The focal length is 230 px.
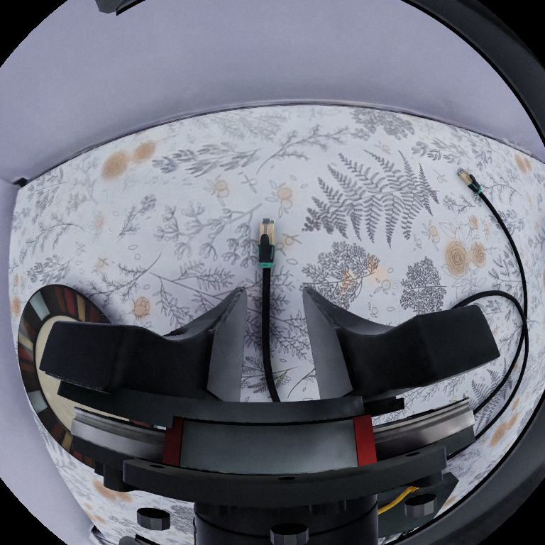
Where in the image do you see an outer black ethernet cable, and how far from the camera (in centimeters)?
[526, 302], 18.7 centimeters

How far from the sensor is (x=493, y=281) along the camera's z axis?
194mm

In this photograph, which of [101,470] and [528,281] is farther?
[528,281]

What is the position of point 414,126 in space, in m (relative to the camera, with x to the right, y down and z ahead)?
(0.170, -0.174, 0.206)

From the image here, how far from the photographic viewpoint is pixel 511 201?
202 mm

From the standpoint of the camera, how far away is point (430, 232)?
0.197 m

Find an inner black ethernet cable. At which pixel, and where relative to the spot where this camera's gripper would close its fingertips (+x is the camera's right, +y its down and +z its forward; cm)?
[266, 276], offset (-0.6, -0.3, 4.2)

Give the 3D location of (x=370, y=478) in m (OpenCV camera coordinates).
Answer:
(0.013, 0.027, 0.020)

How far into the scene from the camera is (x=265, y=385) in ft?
0.615

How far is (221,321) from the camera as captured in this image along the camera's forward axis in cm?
9.3

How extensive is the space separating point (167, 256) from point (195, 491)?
198mm

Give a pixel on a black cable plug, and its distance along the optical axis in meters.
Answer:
(265, 226), 0.183 meters

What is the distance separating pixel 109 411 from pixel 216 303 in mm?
168

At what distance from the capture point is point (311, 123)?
0.205 m

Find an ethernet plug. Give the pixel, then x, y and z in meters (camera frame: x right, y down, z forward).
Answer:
[470,179], at (0.234, -0.110, 0.193)

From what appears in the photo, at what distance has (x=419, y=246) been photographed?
0.196 m

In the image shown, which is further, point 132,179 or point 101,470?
point 132,179

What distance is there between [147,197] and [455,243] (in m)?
0.321

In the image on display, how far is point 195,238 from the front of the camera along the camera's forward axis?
7.72 inches

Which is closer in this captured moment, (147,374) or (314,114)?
(147,374)

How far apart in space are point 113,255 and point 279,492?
0.786 feet
